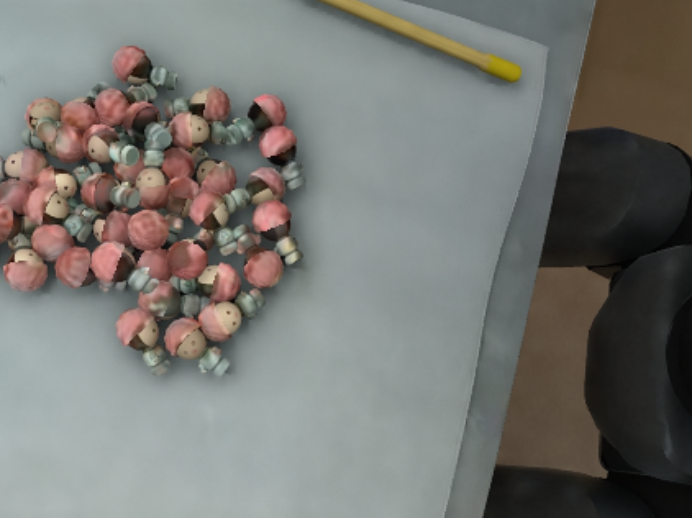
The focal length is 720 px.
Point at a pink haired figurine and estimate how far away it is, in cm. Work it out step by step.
Position in the image: (123, 266)
Opposite edges: (96, 247), (144, 293)
Span in the image = √((144 − 96)² + (293 − 247)²) = 66 px
Actual span ≈ 3.0 cm
Distance = focal length × actual span ÷ span in the image = 720 × 3.0 ÷ 66 = 32.7 cm
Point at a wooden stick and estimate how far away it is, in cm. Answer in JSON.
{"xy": [484, 64], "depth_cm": 38.8}
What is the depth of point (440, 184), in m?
0.378
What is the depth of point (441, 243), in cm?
36.9
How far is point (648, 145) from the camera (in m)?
0.465
